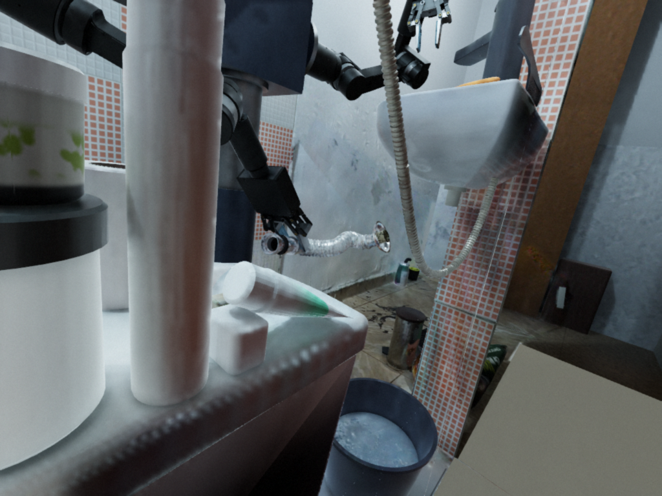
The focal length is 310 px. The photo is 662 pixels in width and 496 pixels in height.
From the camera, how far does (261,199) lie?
23.98 inches

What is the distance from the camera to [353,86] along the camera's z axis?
0.993m

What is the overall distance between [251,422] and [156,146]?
190mm

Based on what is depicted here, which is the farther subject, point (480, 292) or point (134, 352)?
point (480, 292)

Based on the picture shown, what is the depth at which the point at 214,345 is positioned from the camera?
21.7 cm

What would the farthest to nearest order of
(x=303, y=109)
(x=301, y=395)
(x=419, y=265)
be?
(x=303, y=109)
(x=419, y=265)
(x=301, y=395)

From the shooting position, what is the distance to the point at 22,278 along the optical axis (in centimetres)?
11.6

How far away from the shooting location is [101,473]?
0.478 ft

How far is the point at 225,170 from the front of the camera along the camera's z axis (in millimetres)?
767

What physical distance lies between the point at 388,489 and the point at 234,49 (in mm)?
1136

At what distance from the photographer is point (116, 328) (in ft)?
0.783

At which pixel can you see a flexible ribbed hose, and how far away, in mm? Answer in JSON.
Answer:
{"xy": [401, 154], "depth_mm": 328}

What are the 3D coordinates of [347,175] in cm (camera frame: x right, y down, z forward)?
(10.5, -46.5, 196.0)

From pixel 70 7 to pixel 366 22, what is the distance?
176.9 cm

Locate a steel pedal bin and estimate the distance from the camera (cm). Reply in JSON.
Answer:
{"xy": [405, 345], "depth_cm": 153.9}

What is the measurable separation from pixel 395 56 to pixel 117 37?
971 millimetres

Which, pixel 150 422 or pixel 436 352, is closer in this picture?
pixel 150 422

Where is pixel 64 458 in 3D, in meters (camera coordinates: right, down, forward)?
(-0.121, 0.096, 0.139)

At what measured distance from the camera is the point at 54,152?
126 mm

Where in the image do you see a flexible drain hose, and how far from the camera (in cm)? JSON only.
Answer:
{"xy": [380, 234], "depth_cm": 85.2}

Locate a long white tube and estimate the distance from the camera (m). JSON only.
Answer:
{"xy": [180, 83], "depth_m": 0.135}
